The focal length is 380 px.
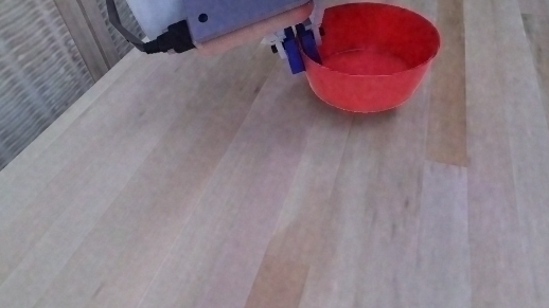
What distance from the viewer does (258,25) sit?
236 millimetres

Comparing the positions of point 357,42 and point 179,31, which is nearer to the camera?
point 179,31

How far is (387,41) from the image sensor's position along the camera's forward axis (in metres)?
0.356

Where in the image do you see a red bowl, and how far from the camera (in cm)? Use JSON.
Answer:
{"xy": [368, 51], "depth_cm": 36.7}

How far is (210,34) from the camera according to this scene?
0.745 feet

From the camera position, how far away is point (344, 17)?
35.2cm

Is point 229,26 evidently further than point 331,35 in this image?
No

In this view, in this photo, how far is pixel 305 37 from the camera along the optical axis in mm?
289

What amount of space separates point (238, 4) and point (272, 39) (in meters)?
0.066

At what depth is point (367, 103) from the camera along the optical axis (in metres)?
0.295

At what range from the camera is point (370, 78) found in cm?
27.0

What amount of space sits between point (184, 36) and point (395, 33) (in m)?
0.207

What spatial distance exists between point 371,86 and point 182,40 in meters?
0.139

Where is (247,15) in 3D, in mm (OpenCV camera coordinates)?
(-16, -84, 224)

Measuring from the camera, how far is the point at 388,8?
0.340 metres

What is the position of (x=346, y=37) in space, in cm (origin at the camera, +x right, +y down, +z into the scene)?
(7.1, -11.6, 36.4)

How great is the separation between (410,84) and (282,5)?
12.6 cm

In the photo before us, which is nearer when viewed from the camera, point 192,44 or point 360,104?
point 192,44
